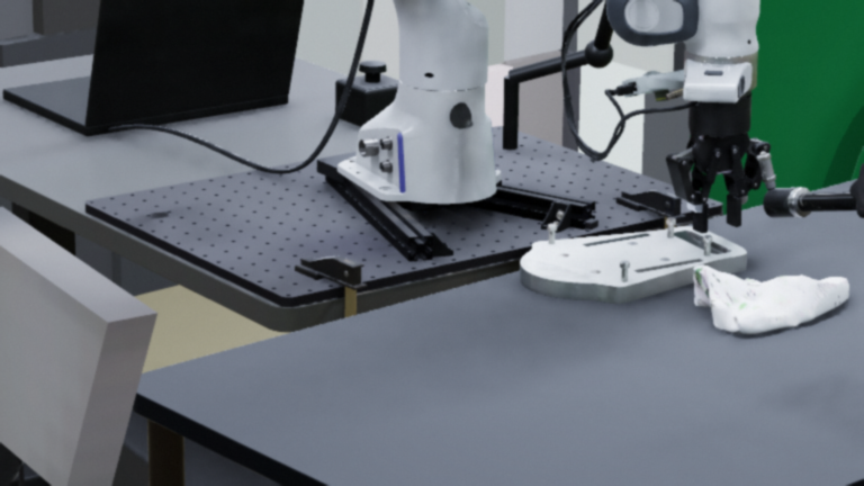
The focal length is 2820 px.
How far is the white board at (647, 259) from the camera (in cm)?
349.1
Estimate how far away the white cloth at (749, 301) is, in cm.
322.6
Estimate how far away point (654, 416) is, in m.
2.948
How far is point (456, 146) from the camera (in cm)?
349.0
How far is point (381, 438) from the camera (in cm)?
288.0
